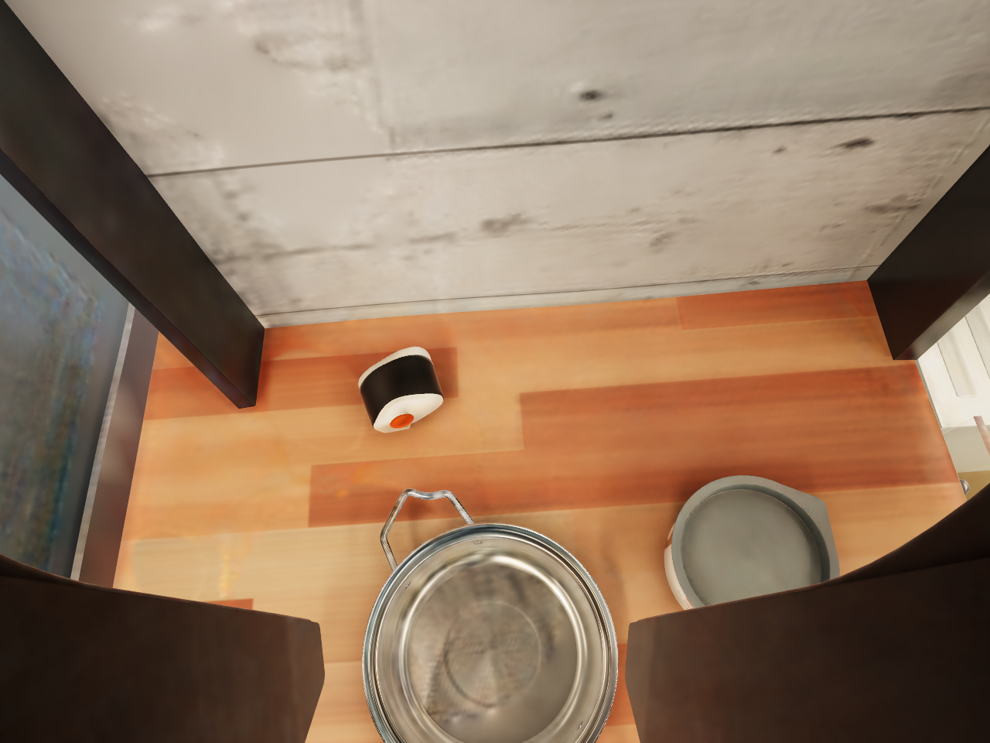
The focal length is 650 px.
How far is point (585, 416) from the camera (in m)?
0.317
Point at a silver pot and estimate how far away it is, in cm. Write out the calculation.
Position in the image: (508, 597)
Opposite edges: (369, 615), (610, 615)
Apparent size = 610 - 369 = 241 px
True size ≈ 9.6 cm
Distance = focal length · true size / apparent size = 650 · 9.6 / 241 = 25.9 cm
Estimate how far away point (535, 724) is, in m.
0.265
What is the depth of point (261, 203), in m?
0.254
